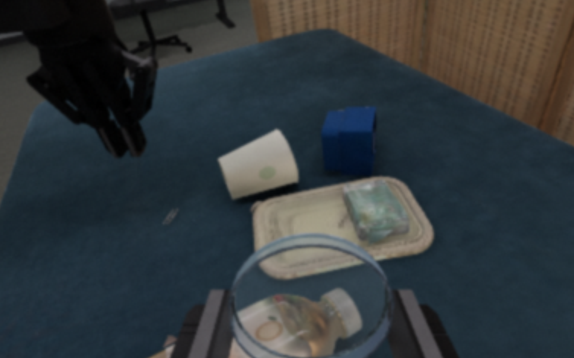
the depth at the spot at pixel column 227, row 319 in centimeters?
approximately 13.1 centimetres

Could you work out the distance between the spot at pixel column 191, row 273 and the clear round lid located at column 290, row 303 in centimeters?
approximately 26.7 centimetres

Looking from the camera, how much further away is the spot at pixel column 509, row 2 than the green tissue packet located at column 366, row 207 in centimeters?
approximately 43.1 centimetres

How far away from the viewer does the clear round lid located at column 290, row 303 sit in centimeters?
approximately 14.2 centimetres

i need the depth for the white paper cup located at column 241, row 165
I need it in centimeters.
approximately 44.7 centimetres

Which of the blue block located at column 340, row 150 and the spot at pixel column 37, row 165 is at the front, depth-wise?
the blue block located at column 340, row 150

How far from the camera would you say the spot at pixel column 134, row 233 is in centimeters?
approximately 45.1 centimetres

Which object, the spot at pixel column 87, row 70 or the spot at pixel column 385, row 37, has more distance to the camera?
the spot at pixel column 385, row 37

